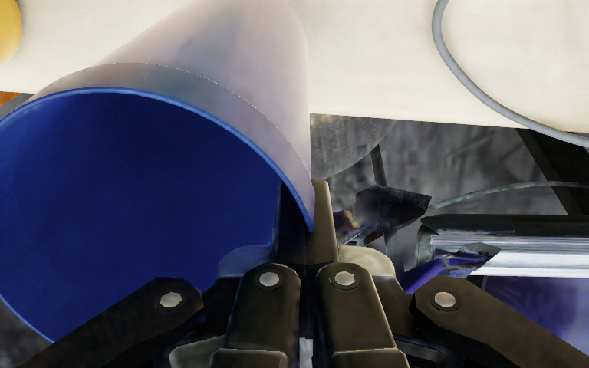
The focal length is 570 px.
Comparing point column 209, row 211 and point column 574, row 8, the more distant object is point column 574, row 8.
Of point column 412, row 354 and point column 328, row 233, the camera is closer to point column 412, row 354.
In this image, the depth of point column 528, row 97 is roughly 0.316 m.
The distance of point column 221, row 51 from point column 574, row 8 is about 0.219 m.
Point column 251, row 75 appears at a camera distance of 0.149 m.
